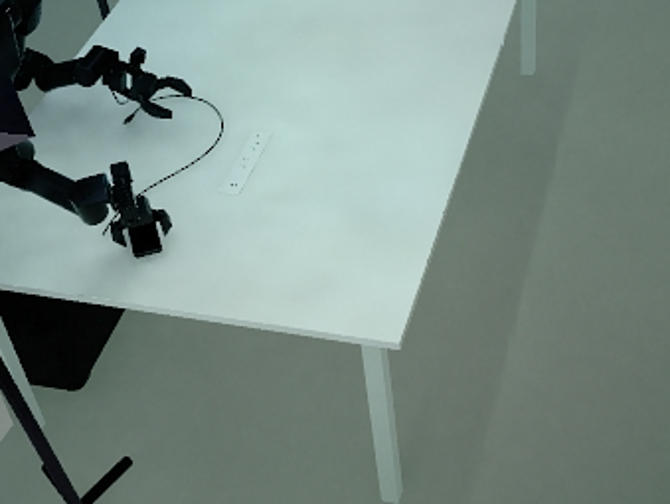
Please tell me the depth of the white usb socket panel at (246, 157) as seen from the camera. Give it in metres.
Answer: Its depth is about 3.35 meters.
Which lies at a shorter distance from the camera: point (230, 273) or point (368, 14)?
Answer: The nearer one is point (230, 273).
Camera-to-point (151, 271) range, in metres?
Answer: I'd estimate 3.02 meters.
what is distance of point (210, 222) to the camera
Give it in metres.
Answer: I'd say 3.15 meters.
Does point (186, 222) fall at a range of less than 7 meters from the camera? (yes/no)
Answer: Yes.
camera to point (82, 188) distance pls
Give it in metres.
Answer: It's roughly 2.80 meters from the lens.
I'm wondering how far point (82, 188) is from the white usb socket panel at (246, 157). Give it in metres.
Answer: I get 0.66 meters.
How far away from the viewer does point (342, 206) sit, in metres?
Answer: Roughly 3.14 meters.
